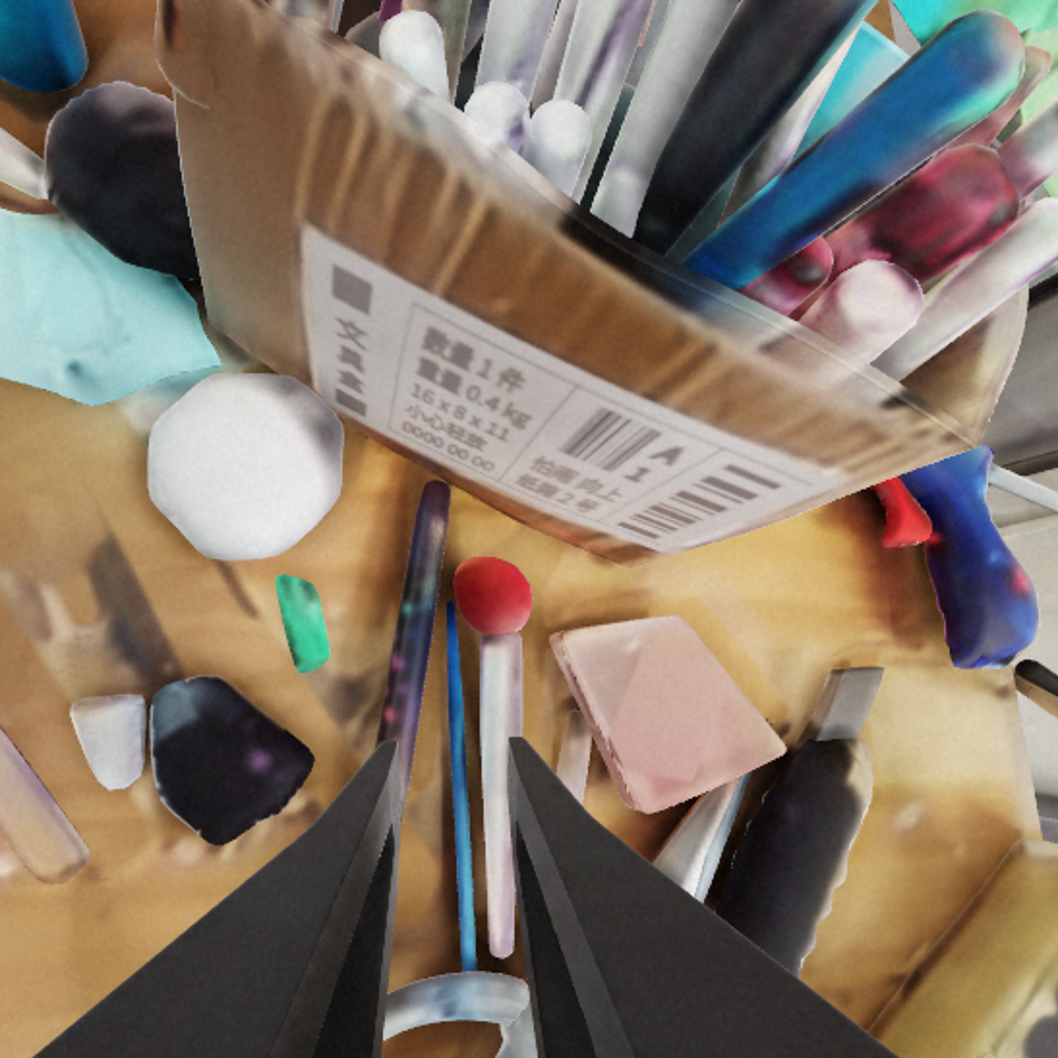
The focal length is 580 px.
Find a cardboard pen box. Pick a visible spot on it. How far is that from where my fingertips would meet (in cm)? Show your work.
Where the fingertips would meet: at (453, 765), depth ≈ 11.4 cm
Cardboard pen box: at (627, 412), depth ≈ 12.7 cm
Forward = object depth − fingertip depth = 12.7 − 11.4 = 1.3 cm
Right of the fingertips ≈ 3.7 cm
Down from the fingertips ≈ -7.2 cm
Distance = √(forward² + right² + down²) = √(1.3² + 3.7² + (-7.2)²) = 8.2 cm
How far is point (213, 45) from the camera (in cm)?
9.7
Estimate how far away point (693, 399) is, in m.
0.118
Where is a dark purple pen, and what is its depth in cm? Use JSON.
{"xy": [397, 685], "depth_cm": 16.8}
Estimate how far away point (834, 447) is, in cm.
12.1
